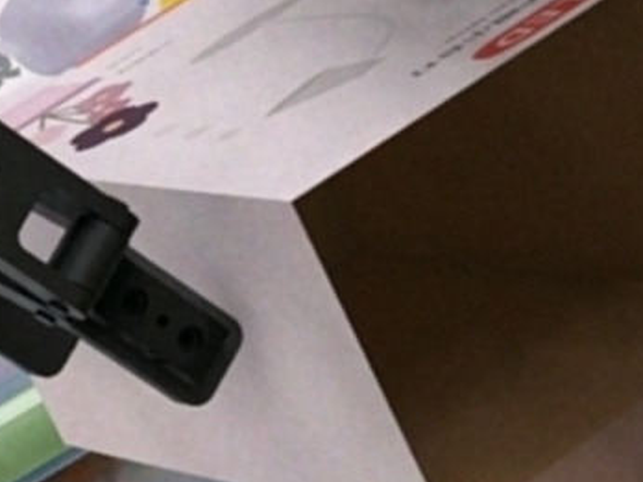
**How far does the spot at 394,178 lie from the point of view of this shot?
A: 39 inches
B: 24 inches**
A

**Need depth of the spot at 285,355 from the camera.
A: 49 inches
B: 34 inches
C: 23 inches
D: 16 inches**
B

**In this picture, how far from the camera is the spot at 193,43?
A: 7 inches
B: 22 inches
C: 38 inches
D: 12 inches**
C

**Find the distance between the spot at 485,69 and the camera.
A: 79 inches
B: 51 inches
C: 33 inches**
C

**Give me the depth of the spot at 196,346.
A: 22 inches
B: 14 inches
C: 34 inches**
C

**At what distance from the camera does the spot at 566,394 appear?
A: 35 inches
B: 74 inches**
A

